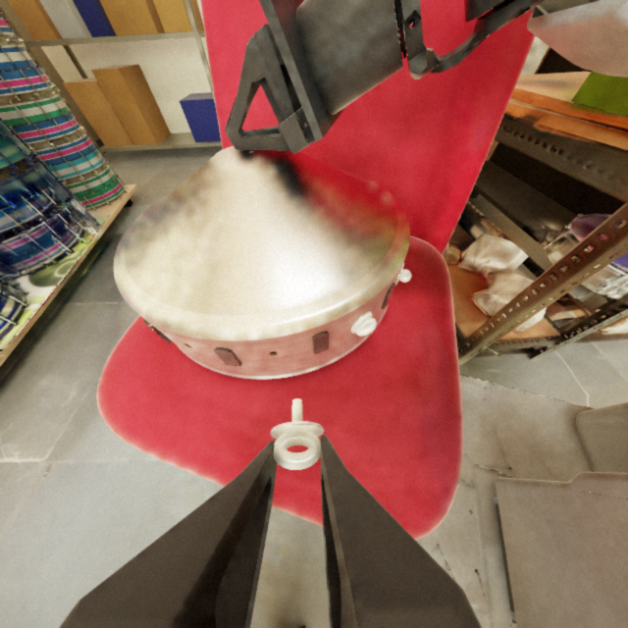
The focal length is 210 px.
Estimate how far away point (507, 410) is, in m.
0.38
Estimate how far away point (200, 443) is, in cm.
20.4
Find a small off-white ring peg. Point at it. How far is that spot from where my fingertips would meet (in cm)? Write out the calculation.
Where the fingertips would meet: at (298, 448), depth: about 10.6 cm
Small off-white ring peg: at (288, 434), depth: about 10.2 cm
Ahead = object depth - fingertip depth = 10.2 - 10.6 = -0.4 cm
Right of the fingertips: about -0.4 cm
Down from the fingertips: about -1.0 cm
Distance = sqrt(ahead^2 + right^2 + down^2) = sqrt((-0.4)^2 + (-0.4)^2 + (-1.0)^2) = 1.1 cm
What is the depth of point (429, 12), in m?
0.25
